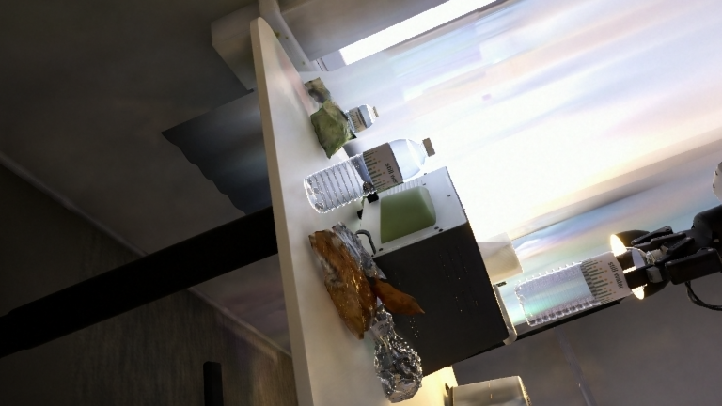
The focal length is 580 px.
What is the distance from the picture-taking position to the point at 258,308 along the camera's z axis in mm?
2189

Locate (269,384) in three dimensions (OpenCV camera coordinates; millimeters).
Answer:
(-361, 716, 2279)

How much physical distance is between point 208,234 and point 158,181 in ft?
2.356

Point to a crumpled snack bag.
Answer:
[335, 246]

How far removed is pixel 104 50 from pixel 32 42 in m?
0.131

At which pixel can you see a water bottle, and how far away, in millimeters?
(570,282), 767 millimeters

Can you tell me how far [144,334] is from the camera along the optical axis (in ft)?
5.334

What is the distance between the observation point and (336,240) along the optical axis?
0.765 metres

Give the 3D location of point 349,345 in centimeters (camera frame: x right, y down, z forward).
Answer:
(-1.5, 18.7, 76.2)

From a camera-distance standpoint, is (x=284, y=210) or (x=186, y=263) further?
(x=186, y=263)

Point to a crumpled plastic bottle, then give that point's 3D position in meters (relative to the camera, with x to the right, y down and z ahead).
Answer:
(406, 369), at (0.065, 0.240, 0.831)

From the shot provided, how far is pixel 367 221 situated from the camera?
1.048 metres

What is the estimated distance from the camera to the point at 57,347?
1.300 m

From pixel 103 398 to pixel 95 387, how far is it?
0.036 m

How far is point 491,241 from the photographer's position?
145.5cm

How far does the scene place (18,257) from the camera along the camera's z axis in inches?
50.76

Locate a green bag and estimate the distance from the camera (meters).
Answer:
(328, 132), 1.082 meters

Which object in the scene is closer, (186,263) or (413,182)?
(186,263)

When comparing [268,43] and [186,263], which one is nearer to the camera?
[186,263]

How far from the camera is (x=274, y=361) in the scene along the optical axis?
7.929ft

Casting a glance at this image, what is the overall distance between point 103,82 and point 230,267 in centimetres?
62.0
